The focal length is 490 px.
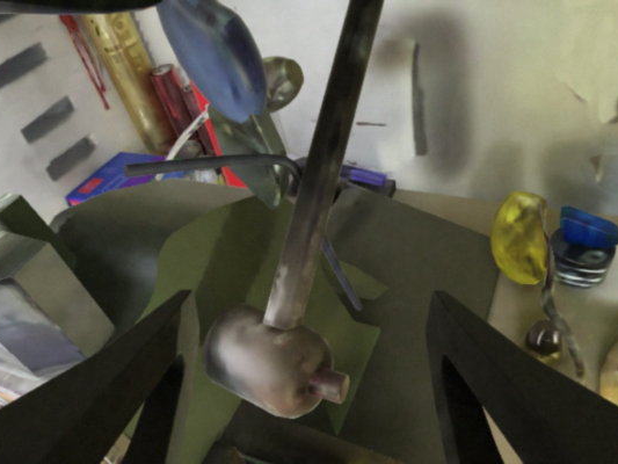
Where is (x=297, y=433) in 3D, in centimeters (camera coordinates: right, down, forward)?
(-0.9, 15.5, 37.9)

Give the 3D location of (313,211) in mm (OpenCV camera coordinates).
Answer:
(2, -9, 215)

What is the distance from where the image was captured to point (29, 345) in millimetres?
178

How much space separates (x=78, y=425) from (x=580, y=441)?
6.1 cm

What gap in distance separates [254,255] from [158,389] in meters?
0.17

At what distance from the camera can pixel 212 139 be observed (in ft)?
2.25

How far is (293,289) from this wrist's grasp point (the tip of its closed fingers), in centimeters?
9.3

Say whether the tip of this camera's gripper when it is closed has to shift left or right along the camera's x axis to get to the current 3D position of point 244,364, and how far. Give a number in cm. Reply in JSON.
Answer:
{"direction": "left", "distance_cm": 2.8}

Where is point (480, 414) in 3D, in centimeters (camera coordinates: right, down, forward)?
(3.5, 3.7, 10.0)

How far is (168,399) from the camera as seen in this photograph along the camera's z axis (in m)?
0.10

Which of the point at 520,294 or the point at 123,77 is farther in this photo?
the point at 123,77

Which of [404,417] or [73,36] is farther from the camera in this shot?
[73,36]

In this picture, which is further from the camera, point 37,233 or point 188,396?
point 37,233

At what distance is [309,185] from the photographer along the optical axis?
21.8 cm

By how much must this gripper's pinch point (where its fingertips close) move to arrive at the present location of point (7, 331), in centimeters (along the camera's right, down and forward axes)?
(-10.7, 1.6, 5.4)

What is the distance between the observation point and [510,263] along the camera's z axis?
0.55 meters

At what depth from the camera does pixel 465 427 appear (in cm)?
9.8

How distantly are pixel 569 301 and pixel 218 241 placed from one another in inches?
18.62

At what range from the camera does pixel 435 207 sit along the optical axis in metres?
0.72

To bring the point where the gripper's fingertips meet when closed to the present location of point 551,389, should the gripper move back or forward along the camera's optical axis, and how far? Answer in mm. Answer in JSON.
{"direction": "back", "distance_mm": 48}

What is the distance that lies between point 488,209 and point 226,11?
581 millimetres

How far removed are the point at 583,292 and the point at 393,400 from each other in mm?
265

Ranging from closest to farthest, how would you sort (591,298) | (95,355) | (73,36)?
(95,355), (591,298), (73,36)

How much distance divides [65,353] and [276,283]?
86 millimetres

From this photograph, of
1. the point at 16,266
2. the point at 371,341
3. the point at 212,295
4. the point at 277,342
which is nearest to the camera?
the point at 16,266

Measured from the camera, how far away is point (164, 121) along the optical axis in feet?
2.65

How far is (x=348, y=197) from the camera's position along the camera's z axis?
0.71 m
